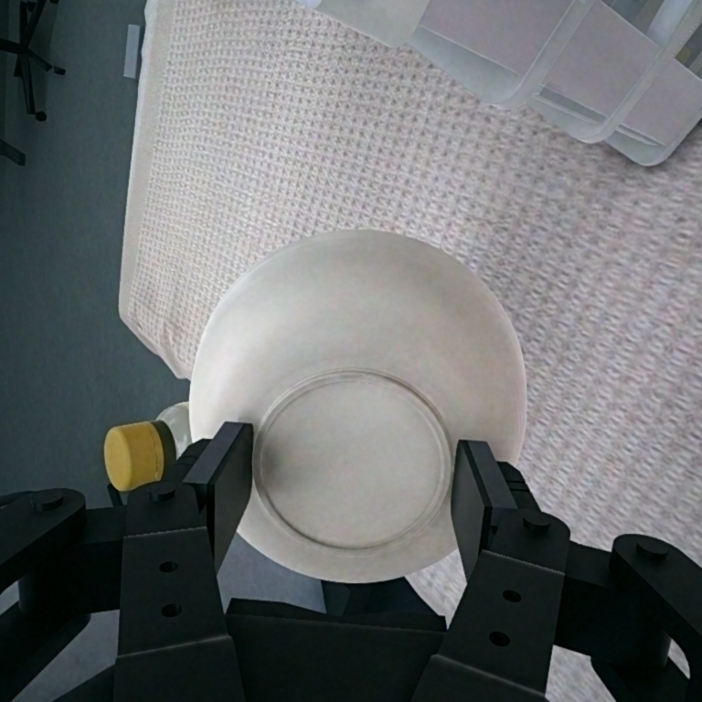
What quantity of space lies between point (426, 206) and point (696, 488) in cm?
22.1

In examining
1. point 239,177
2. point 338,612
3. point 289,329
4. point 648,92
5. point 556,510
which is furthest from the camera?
point 239,177

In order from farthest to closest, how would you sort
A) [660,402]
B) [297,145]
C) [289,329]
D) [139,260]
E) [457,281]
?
1. [139,260]
2. [297,145]
3. [660,402]
4. [457,281]
5. [289,329]

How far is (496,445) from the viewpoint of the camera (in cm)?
15.6

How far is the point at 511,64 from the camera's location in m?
0.174

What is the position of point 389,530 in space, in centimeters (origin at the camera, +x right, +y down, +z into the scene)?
(1.0, 4.8, 15.6)

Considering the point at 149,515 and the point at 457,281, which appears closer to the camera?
the point at 149,515

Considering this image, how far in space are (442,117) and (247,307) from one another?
0.256 meters

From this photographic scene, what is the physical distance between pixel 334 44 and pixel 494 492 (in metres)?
0.409

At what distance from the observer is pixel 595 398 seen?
306 millimetres

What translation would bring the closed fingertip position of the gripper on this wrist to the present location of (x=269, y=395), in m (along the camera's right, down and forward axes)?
(-0.022, -0.019, 0.001)

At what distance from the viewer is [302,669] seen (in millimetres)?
71

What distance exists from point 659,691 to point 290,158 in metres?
0.453

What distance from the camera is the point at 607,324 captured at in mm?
299

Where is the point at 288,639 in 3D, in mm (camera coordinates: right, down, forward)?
(-8, 38, 76)

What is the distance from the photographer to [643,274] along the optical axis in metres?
0.284

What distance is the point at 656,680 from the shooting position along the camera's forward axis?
3.85 inches

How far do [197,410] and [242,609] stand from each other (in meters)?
0.090

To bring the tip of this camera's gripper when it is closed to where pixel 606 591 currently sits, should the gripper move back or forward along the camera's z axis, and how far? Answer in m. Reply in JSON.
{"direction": "back", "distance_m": 0.052}

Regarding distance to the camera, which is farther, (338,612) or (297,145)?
(297,145)

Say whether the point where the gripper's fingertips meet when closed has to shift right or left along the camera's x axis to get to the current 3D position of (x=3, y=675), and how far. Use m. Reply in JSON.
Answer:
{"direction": "left", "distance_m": 0.054}

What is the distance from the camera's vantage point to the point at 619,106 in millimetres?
220

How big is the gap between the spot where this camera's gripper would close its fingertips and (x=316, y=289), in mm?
49

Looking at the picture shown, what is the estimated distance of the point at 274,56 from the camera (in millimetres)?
488

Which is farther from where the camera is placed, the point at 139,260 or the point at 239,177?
the point at 139,260

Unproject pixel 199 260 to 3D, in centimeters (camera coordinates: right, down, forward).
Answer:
(-15.5, -9.3, 60.0)

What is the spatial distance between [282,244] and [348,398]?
1.204 ft
